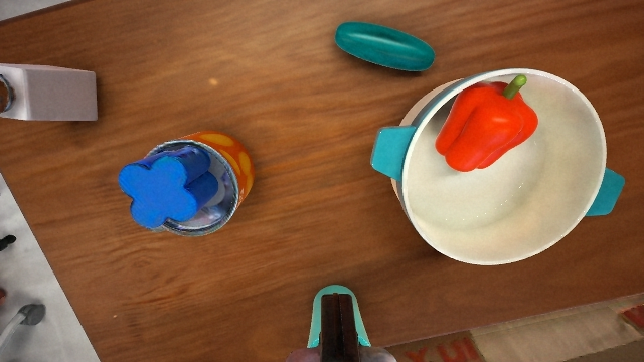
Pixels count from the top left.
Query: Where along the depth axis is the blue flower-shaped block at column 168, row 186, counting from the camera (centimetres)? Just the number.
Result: 17.0
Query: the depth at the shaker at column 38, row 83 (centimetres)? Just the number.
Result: 19.1
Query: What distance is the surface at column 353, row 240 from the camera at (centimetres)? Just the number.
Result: 27.4
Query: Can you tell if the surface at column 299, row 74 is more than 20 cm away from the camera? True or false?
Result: True
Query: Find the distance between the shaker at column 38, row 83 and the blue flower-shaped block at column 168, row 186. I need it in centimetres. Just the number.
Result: 10.8
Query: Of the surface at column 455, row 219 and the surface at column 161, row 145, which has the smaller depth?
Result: surface at column 161, row 145
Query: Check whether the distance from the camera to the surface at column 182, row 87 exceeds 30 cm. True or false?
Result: False
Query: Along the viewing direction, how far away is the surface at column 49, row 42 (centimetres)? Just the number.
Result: 23.2
